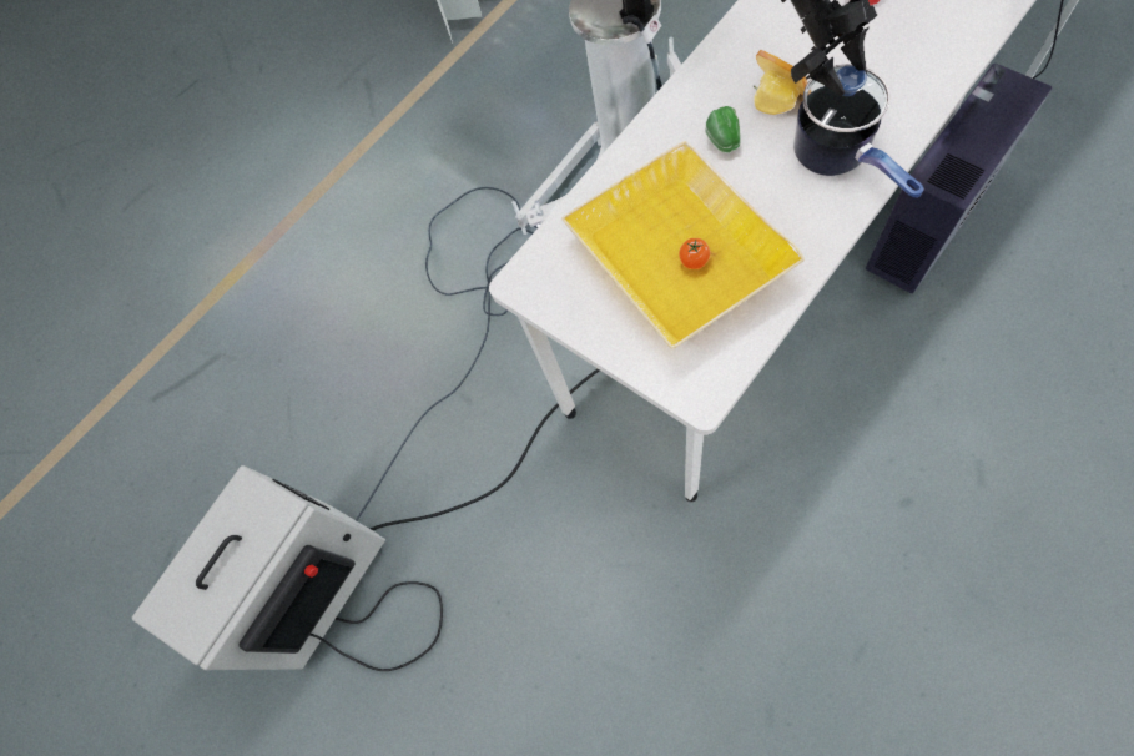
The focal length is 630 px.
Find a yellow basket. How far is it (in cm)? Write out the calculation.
Pixel: (651, 255)
Edges: (628, 173), (739, 304)
Size in pixels = √((739 - 628)² + (304 - 173)²) = 172 px
Actual size ≈ 38.3 cm
Distance from the camera = focal length × actual size / size in pixels = 630 × 38.3 / 172 = 140.3 cm
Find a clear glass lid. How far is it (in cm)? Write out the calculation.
Pixel: (853, 107)
Edges: (812, 119), (882, 78)
Size in pixels = √((882 - 812)² + (119 - 78)²) = 81 px
Actual size ≈ 17.2 cm
Distance from the camera = focal length × actual size / size in pixels = 630 × 17.2 / 81 = 133.8 cm
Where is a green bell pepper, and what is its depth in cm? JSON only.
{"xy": [727, 135], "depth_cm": 138.1}
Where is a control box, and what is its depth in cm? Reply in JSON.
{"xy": [297, 552], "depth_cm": 163.1}
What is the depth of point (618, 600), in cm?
190.4
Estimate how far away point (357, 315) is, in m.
2.303
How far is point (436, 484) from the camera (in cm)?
207.6
